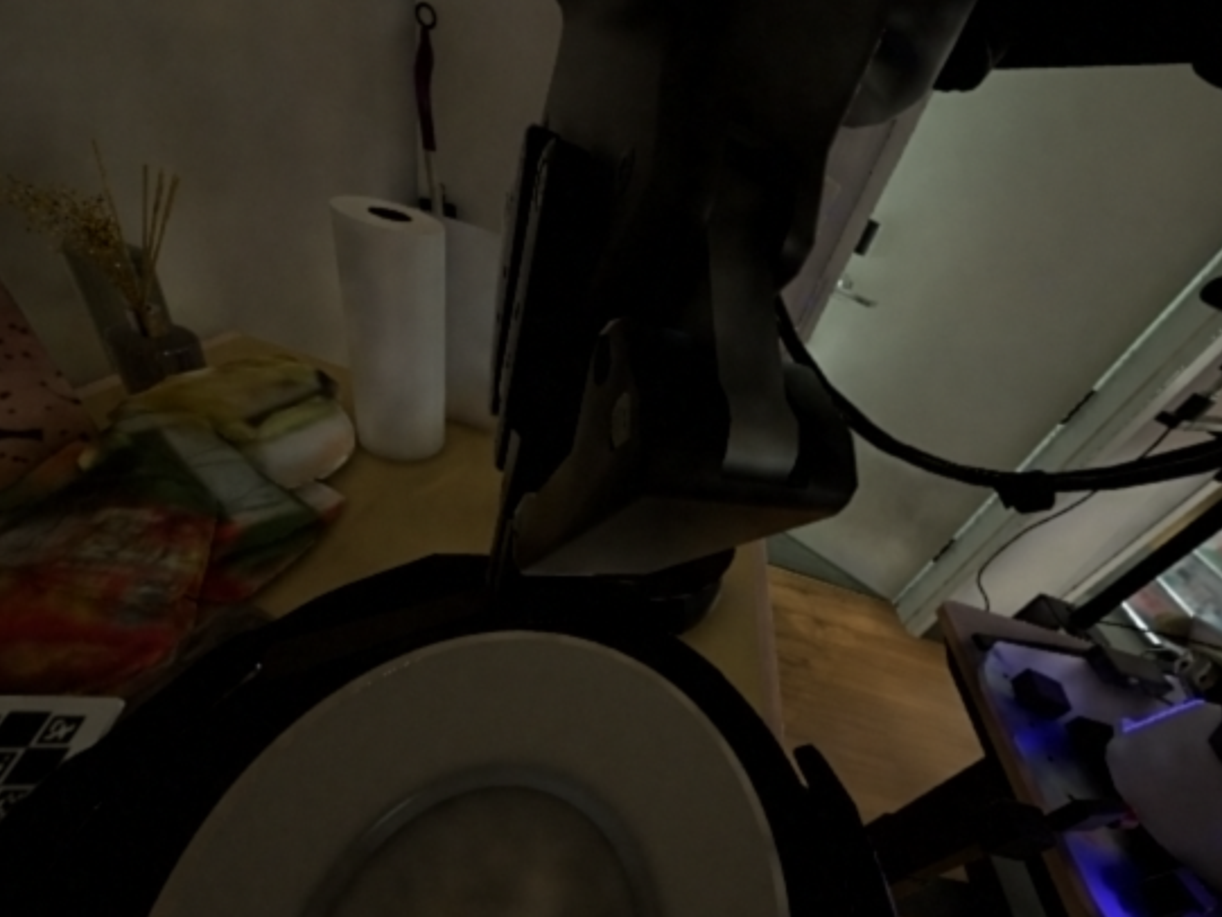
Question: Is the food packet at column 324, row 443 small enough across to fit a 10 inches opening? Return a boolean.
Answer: True

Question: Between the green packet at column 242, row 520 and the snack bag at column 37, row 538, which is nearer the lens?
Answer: The snack bag

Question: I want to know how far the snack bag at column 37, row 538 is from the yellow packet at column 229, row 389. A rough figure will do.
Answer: Roughly 10 inches

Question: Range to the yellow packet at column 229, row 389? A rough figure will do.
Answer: Roughly 22 inches

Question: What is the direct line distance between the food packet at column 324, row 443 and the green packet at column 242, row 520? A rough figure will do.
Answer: Roughly 6 inches

